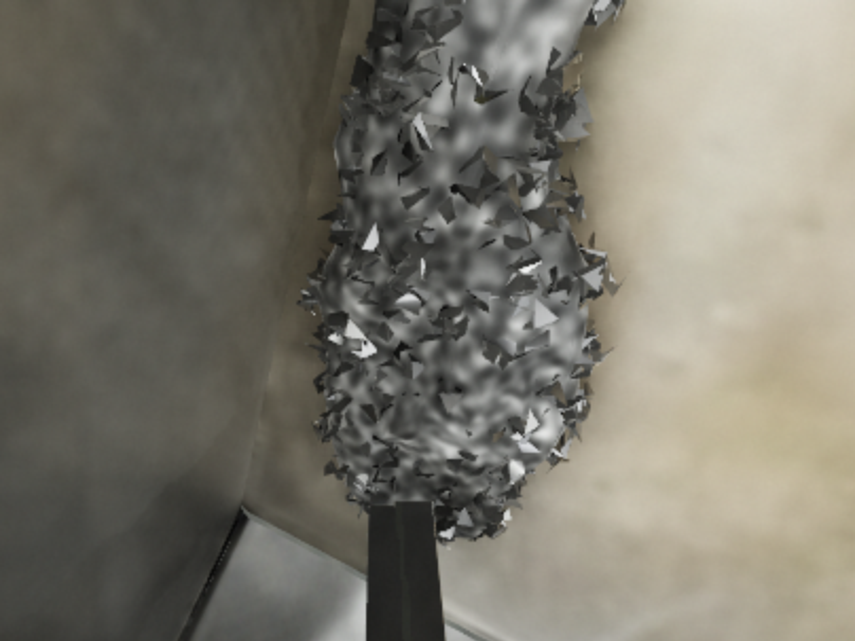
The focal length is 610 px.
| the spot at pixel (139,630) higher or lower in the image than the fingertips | lower |
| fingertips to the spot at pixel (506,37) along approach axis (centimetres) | 1.9 |
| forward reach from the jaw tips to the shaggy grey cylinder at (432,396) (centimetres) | 2.0 |
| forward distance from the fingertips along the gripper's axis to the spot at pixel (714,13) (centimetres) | 2.6 |
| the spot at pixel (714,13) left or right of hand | right |
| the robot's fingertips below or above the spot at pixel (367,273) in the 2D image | below |
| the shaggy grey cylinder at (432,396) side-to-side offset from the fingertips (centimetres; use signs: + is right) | 0.7 |
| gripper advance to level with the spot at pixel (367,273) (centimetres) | 2.4 |
